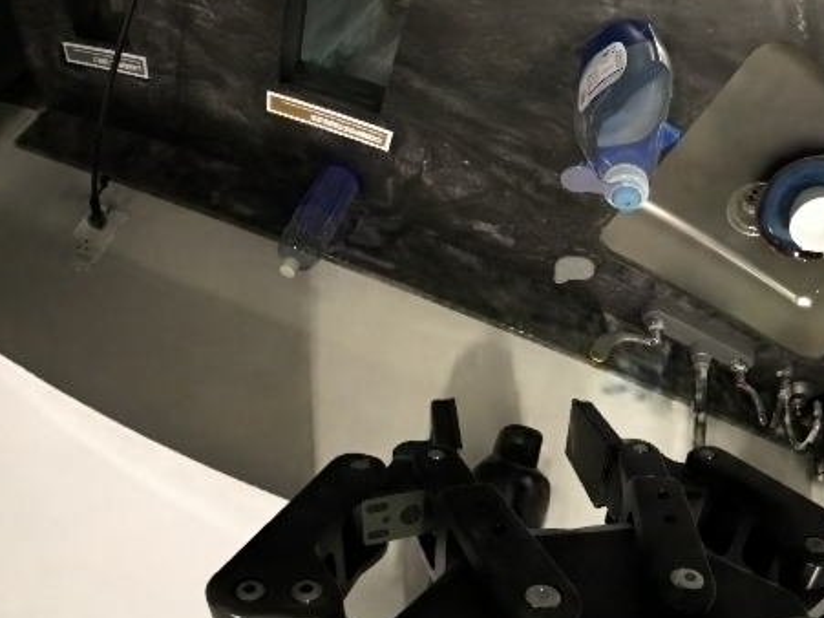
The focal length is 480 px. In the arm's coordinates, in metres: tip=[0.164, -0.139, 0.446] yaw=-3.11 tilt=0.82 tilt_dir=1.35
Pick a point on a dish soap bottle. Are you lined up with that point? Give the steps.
Dish soap bottle: pixel (633, 52)
Going straight down, the gripper lands at: (580, 6)
Gap right in the picture: about 0.049 m
Gap up in the picture: about 0.000 m
Picture right, in the arm's axes = (cos(yaw), sin(yaw)) = (cos(-3.11), sin(-3.11)) = (-1.000, -0.032)
Picture up, in the arm's axes = (-sin(yaw), cos(yaw)) = (0.032, -1.000)
Move = gap right * picture right + gap up * picture up = 0.049 * (-1.000, -0.032) + 0.000 * (0.032, -1.000) = (-0.049, -0.002) m
Goal = tip + move = (0.164, -0.139) + (-0.049, -0.002) = (0.115, -0.141) m
Distance to move = sqrt((-0.049)^2 + (-0.002)^2) = 0.049 m
Lined up (within 0.02 m)? 0.049 >= 0.02, so no
